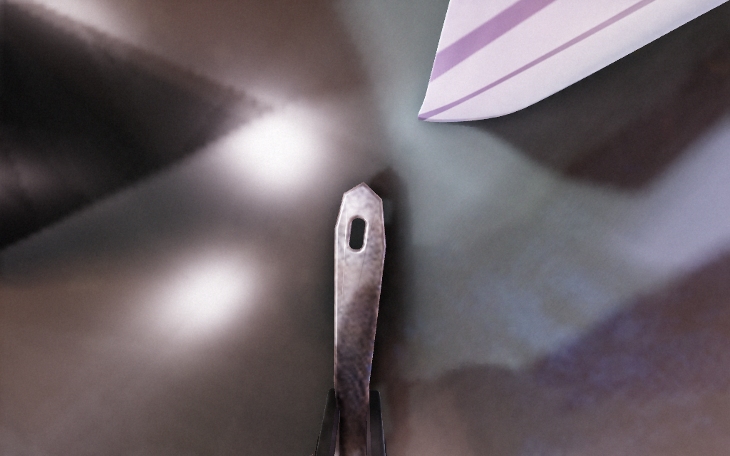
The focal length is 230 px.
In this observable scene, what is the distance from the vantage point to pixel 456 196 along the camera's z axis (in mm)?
100

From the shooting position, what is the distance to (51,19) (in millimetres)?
90

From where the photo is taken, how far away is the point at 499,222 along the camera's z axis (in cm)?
10.2

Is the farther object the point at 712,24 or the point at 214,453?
the point at 214,453

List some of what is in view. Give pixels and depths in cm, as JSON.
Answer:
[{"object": "metal spatula", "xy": [364, 274], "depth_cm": 8.8}]

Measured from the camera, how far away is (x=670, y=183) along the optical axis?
0.322ft

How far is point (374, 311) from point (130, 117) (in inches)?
5.08

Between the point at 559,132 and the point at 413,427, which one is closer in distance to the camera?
the point at 559,132

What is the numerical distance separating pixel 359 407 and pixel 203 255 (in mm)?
95

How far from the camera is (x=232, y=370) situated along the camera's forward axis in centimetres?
11.6

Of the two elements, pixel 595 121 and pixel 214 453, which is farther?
pixel 214 453

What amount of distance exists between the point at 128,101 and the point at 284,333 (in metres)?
0.121

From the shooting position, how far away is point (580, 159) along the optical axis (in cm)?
9.7

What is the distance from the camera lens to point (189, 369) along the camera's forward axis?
0.116 m

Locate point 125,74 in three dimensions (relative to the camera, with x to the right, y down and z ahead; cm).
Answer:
(-9.7, -6.3, 9.3)

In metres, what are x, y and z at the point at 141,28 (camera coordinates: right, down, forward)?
(-0.088, -0.079, 0.090)

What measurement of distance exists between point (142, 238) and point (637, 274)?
0.228 meters

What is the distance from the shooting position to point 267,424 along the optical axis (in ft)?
0.398
